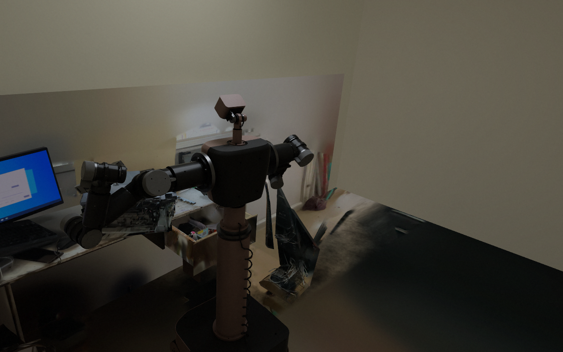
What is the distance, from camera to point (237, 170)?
4.800 feet

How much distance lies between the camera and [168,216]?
1709 mm

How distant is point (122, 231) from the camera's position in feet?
5.455

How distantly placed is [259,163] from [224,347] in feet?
3.221

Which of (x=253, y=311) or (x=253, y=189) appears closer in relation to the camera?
(x=253, y=189)

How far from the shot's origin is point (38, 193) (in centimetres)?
167.0

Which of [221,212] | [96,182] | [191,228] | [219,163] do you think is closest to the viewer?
[96,182]

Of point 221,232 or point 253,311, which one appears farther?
point 253,311

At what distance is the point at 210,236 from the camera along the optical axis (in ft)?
5.777

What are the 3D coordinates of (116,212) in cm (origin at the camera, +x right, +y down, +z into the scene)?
(-58.0, 12.8, 125.0)

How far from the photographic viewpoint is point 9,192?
157.3 cm

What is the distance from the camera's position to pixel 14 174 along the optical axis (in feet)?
5.179

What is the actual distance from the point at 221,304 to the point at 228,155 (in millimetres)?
820

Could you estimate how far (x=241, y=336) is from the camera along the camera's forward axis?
6.118 feet

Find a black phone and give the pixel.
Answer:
(53, 255)

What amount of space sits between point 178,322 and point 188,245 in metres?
0.493

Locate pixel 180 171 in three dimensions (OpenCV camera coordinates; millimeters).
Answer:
(-384, -16, 1345)

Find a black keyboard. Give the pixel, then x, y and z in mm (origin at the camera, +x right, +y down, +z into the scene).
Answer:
[13,238], at (-1106, 259, 1464)

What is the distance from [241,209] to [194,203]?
0.535m
